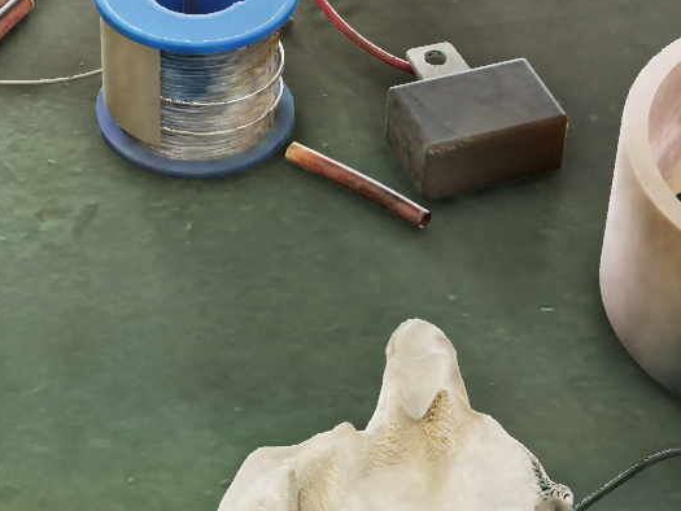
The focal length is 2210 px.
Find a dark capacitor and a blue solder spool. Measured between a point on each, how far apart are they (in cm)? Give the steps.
Dark capacitor: pixel (514, 118), depth ≈ 51.9 cm
Blue solder spool: pixel (166, 65), depth ≈ 50.7 cm
Difference across the image ≈ 8.2 cm
Depth difference = 51.9 − 50.7 = 1.2 cm
Total distance = √(difference across the image² + depth difference²) = √(8.2² + 1.2²) = 8.3 cm
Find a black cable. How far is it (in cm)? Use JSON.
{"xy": [586, 501], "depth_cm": 36.8}
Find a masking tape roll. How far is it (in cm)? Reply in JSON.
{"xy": [673, 305], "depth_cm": 46.1}
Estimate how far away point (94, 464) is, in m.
0.457
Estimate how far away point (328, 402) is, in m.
0.473
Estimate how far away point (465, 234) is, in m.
0.514
